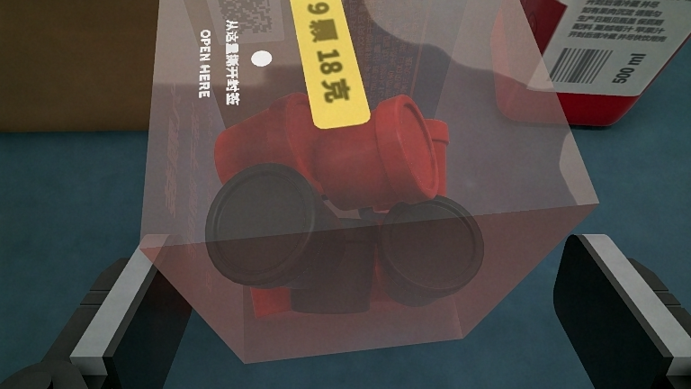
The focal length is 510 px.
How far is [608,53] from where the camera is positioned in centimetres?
18.7

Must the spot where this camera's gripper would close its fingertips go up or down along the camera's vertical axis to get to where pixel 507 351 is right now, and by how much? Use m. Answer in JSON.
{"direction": "down", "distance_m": 0.043}

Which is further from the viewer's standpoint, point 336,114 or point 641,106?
point 641,106

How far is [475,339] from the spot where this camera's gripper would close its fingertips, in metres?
0.09

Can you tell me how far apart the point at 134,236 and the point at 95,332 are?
0.13 meters

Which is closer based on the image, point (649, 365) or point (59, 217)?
point (649, 365)

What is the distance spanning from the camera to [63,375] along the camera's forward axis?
7.4 cm

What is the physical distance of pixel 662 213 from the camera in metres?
0.21

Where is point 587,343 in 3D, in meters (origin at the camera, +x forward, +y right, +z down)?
(0.103, 0.049, 0.030)

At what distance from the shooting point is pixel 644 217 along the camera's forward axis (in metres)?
0.21

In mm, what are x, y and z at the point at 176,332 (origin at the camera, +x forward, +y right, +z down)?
(108, -36, 30)

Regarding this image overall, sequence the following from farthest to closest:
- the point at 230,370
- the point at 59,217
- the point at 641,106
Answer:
1. the point at 641,106
2. the point at 59,217
3. the point at 230,370

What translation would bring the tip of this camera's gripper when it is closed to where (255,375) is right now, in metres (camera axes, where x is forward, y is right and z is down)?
(0.057, -0.038, 0.050)

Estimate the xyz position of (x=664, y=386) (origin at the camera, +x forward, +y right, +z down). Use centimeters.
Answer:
(8.0, 5.1, 3.1)

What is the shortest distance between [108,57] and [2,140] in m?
0.08

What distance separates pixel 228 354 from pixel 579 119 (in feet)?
0.58

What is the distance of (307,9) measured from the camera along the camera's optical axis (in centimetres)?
11.0

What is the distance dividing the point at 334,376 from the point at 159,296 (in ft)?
0.32

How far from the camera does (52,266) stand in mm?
195

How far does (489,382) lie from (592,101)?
0.401 feet

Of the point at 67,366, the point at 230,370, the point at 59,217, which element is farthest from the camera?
the point at 59,217

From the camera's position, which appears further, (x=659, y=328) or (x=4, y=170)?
(x=4, y=170)

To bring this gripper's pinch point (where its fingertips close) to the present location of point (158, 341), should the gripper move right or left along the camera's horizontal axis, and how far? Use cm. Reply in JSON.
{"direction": "left", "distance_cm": 4.3}

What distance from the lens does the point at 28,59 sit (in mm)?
180

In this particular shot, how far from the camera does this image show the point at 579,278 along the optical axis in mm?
106

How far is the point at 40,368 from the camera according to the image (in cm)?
7.5
